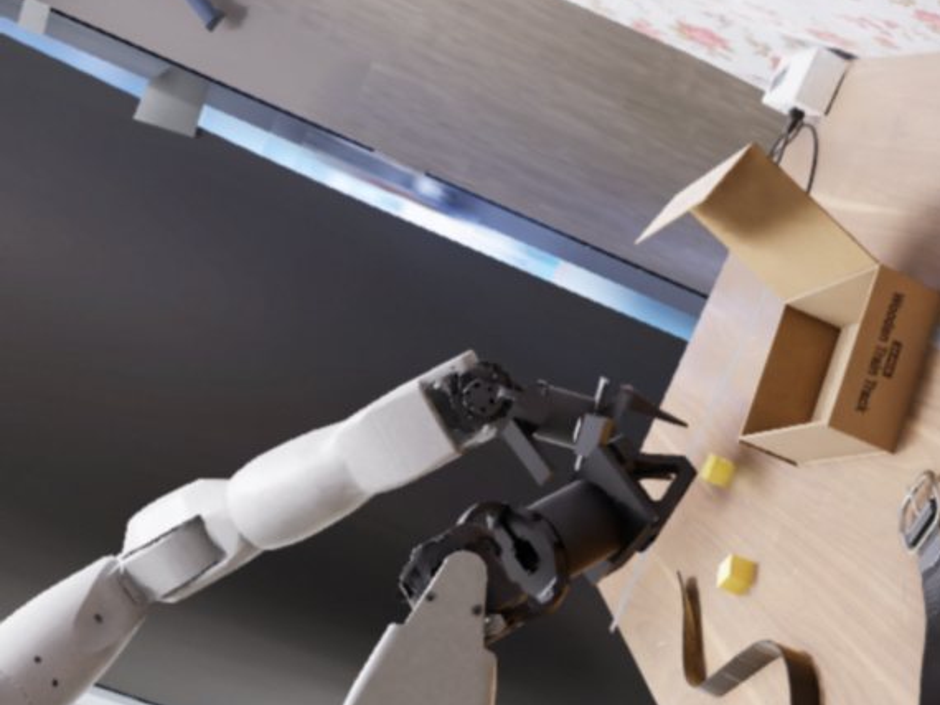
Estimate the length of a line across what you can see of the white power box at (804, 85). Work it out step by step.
Real size ≈ 7.6 cm
Edges: (795, 107), (821, 48)
Size in pixels = √((821 − 795)² + (107 − 48)²) = 64 px
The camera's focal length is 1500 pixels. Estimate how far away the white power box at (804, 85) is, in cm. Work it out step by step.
Distance from the camera = focal length × real size / size in pixels = 1500 × 7.6 / 64 = 178.1 cm
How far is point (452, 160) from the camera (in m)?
3.053
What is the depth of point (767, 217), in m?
1.336
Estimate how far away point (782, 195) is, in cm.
128.4
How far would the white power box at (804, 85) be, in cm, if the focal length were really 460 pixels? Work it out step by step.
Distance from the camera = focal length × real size / size in pixels = 460 × 7.6 / 64 = 54.6 cm
